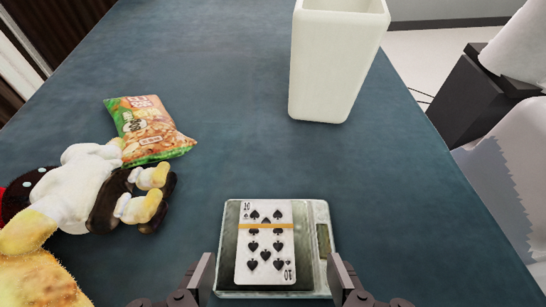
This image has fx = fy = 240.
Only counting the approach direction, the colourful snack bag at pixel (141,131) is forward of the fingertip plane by 20 centimetres.
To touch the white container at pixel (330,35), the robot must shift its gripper 7 centimetres right, 19 centimetres up and 14 centimetres forward.
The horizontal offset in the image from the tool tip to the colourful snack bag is 19 centimetres left.
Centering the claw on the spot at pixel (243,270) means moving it 3 centimetres left and 4 centimetres down.
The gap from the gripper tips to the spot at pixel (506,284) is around 26 centimetres.
